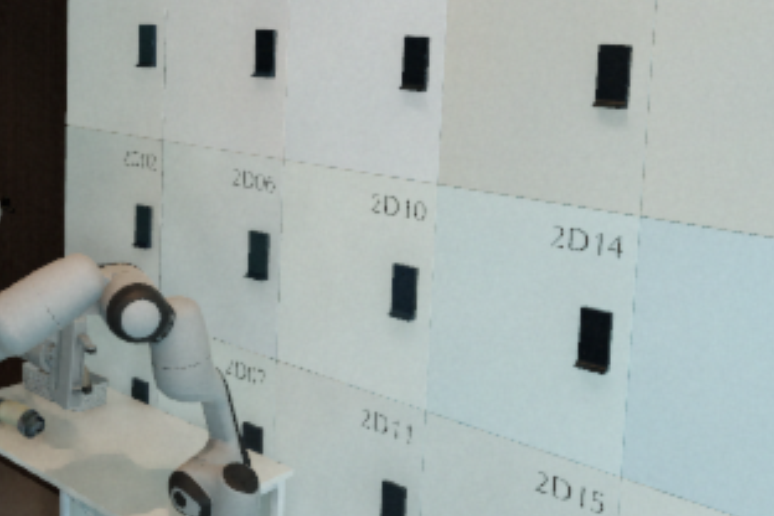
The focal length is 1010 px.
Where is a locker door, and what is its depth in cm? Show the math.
Pixel: (234, 256)
Opposite edges: (217, 339), (224, 149)
Size in pixels = sqrt((224 - 217)^2 + (339 - 149)^2) = 190 px
Actual size ≈ 43.7 cm
Distance = focal length * actual size / size in pixels = 1010 * 43.7 / 190 = 232.3 cm
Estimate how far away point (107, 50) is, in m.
2.521
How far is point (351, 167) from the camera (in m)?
2.017
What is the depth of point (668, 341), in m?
1.601
